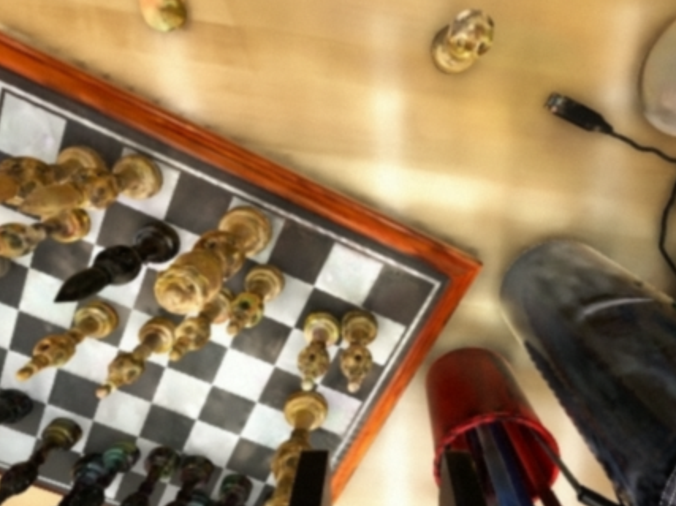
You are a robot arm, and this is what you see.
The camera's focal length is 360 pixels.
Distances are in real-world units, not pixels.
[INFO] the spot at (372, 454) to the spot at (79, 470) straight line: 252mm
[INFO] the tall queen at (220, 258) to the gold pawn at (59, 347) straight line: 141mm
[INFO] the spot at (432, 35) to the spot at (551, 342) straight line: 209mm
